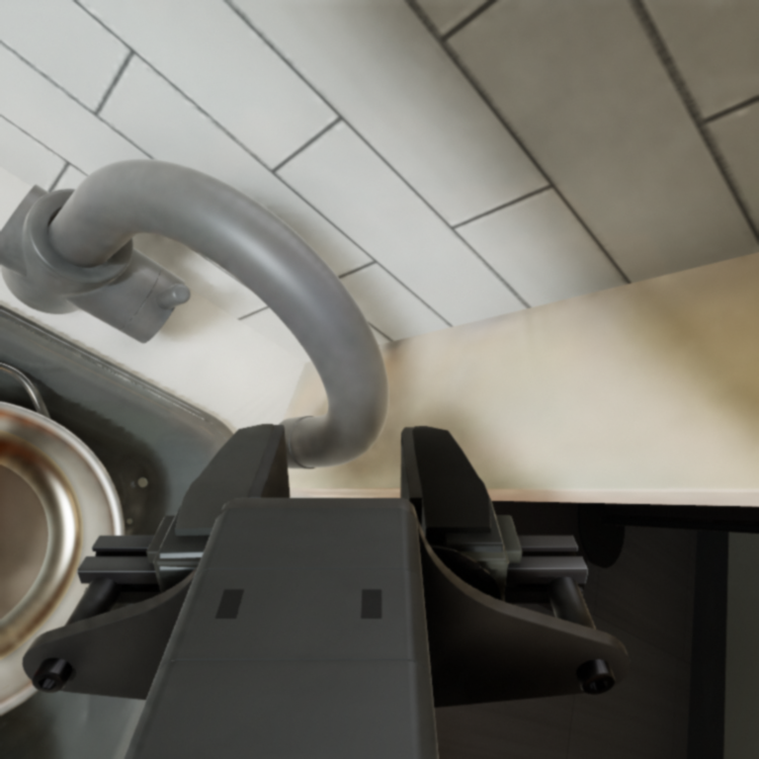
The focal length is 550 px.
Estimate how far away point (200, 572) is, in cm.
6.7
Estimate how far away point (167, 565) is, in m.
0.10
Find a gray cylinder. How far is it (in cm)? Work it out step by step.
Pixel: (164, 299)
Opposite edges: (136, 340), (178, 277)
Size in the image = √((178 - 136)² + (340 - 277)²) = 76 px
Physical size ≈ 3.1 cm
Distance from the camera = focal length · physical size / size in the image = 550 · 3.1 / 76 = 22.4 cm
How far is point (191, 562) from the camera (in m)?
0.10
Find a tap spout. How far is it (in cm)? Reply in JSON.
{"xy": [218, 214], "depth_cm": 14.0}
